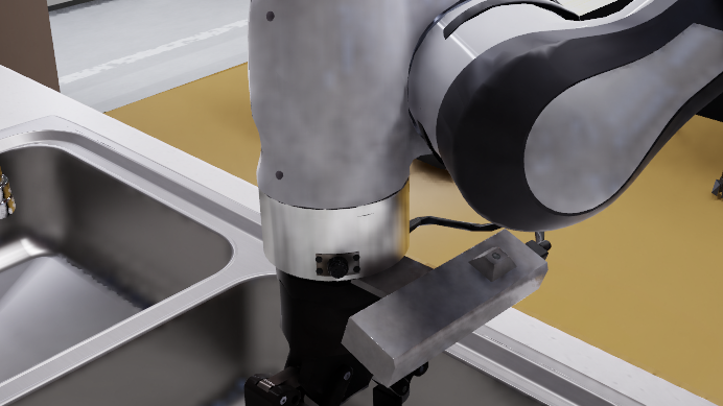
What's the range from the camera to the spot at pixel column 579, row 392, in metres? Leave out the unit.

0.692

how far away is the spot at pixel column 281, row 210 from the spot at pixel column 672, row 354
Measure in metres. Leave out the unit.

1.825

Which is closer to where the photo was taken from, the spot at pixel column 465, row 181 or the spot at pixel column 562, row 261?

spot at pixel column 465, row 181

If you stretched a string from the spot at pixel column 562, row 261 straight to the spot at pixel column 579, row 392, how long would it be, in metres? Leave out the unit.

1.847

